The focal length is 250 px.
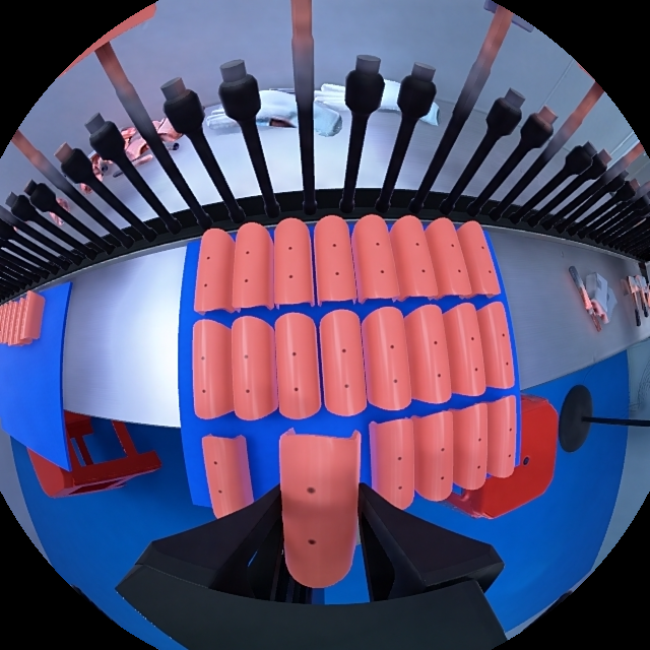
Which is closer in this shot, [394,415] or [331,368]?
[331,368]

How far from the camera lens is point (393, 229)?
21.0 centimetres

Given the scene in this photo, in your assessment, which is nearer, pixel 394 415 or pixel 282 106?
pixel 394 415

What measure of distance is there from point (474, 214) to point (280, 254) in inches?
9.24

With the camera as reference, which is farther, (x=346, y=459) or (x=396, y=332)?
(x=396, y=332)

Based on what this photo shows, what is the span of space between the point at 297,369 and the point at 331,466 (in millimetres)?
101

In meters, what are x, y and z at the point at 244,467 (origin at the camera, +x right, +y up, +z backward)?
(-0.067, -0.118, -0.177)

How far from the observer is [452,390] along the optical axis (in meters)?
0.188

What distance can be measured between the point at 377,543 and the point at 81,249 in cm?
42.0

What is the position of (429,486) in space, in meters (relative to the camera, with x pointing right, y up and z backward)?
(0.082, -0.128, -0.158)

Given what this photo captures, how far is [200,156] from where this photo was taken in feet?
0.493

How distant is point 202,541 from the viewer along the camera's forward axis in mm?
38

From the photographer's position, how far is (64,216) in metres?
0.150

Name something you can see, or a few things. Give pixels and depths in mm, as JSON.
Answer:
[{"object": "black conveyor", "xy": [578, 213], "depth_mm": 207}]

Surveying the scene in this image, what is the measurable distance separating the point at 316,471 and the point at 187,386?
0.174 meters

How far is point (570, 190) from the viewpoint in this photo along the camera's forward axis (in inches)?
6.56

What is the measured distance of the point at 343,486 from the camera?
0.078 metres

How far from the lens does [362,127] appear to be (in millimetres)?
142
